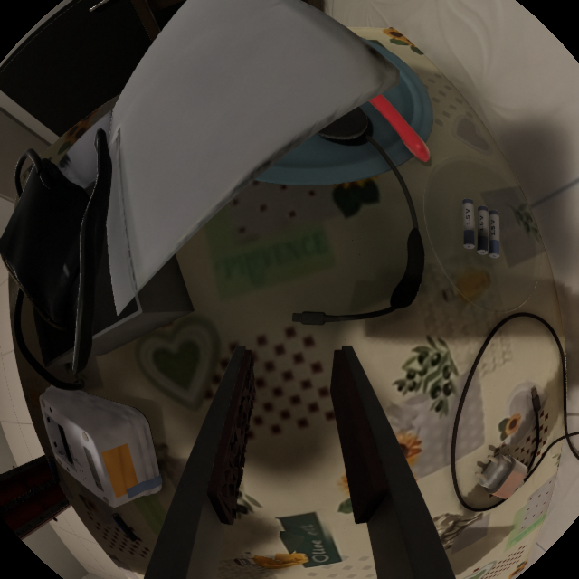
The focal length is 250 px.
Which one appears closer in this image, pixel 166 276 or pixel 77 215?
pixel 77 215

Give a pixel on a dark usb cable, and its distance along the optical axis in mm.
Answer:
(412, 283), 155 mm

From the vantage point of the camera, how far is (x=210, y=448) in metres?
0.044

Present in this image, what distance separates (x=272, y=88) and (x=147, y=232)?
0.064m

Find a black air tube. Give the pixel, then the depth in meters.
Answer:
(37, 368), 0.101 meters

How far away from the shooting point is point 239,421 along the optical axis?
2.22 inches

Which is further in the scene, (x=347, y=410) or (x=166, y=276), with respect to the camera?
(x=166, y=276)

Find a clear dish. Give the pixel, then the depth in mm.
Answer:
[485, 280], 164 mm

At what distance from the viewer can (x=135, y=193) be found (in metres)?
0.086

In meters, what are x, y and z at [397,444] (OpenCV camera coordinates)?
(0.023, 0.033, 0.044)

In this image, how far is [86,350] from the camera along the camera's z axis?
0.061 meters

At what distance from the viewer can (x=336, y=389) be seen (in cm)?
7.9

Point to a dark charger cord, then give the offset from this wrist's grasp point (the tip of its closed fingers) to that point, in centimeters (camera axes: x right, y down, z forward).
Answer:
(473, 367), offset (14.9, 3.4, 7.4)

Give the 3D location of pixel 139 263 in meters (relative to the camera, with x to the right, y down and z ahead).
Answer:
(-0.057, -0.010, 0.085)

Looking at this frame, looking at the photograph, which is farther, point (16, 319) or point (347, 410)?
point (16, 319)

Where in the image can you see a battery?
(491, 219)

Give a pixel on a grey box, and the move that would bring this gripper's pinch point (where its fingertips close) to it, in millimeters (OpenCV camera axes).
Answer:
(309, 67), offset (3, -81, -45)

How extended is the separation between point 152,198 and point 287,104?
5.8 cm

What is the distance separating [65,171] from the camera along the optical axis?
125 millimetres

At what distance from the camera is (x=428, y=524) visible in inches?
0.98

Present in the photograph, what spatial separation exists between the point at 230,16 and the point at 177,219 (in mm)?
83

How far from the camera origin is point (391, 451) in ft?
0.139

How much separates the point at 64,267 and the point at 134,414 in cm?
13.0
